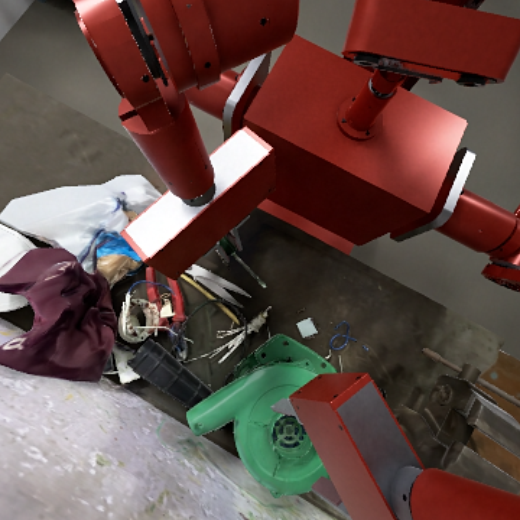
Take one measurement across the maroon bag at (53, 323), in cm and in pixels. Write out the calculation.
Real size: about 21.5 cm
Edges: (49, 375), (59, 247)
Apparent size = sqrt((59 - 49)^2 + (375 - 247)^2) = 128 px
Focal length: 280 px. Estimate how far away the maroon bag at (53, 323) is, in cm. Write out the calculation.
Depth = focal length * real size / apparent size = 280 * 21.5 / 128 = 47.0 cm
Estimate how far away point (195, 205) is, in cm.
26.1
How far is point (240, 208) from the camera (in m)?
0.31
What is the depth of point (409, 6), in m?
0.23
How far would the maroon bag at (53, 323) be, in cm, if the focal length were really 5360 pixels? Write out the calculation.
Depth = focal length * real size / apparent size = 5360 * 21.5 / 128 = 900.3 cm
